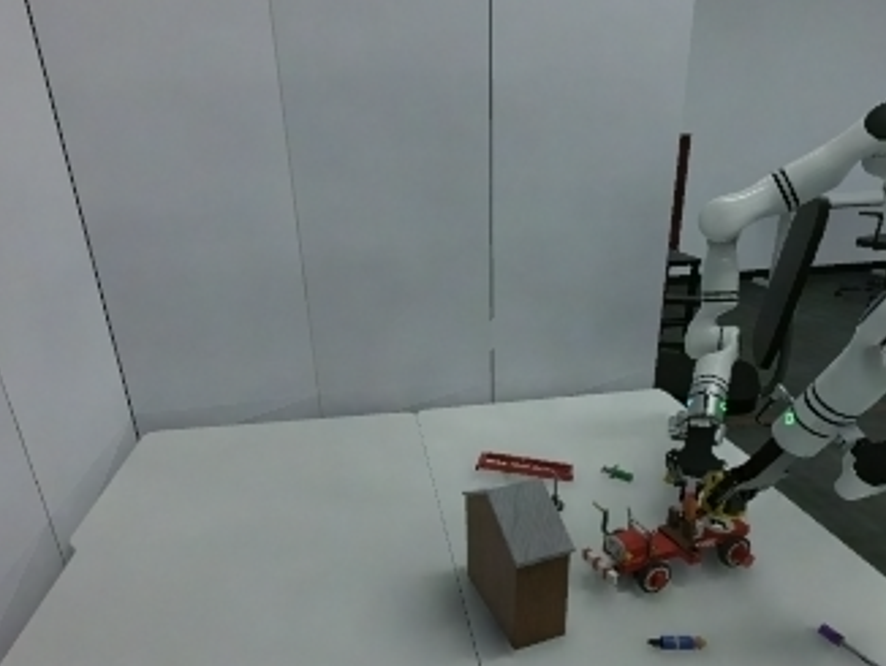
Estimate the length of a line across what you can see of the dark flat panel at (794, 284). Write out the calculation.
Physical span ≈ 69.4 cm
Edge pixels: (740, 415), (829, 201)
Apparent span = √((829 − 740)² + (415 − 201)²) = 232 px
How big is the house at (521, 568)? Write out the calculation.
Physical span ≈ 19.9 cm
Edge pixels: (516, 481), (527, 646)
Apparent span = √((527 − 516)² + (646 − 481)²) = 165 px
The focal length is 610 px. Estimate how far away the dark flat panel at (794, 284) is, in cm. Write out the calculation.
Distance = focal length × physical span ÷ apparent span = 610 × 69.4 ÷ 232 = 182.5 cm
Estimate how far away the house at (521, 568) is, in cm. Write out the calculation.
Distance = focal length × physical span ÷ apparent span = 610 × 19.9 ÷ 165 = 73.6 cm
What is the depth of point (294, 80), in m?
1.146
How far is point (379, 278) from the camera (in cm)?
130.6
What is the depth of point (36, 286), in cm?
98.5
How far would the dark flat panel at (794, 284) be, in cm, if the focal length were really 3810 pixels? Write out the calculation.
Distance = focal length × physical span ÷ apparent span = 3810 × 69.4 ÷ 232 = 1139.7 cm
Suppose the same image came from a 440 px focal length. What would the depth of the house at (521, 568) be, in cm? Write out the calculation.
Distance = focal length × physical span ÷ apparent span = 440 × 19.9 ÷ 165 = 53.1 cm
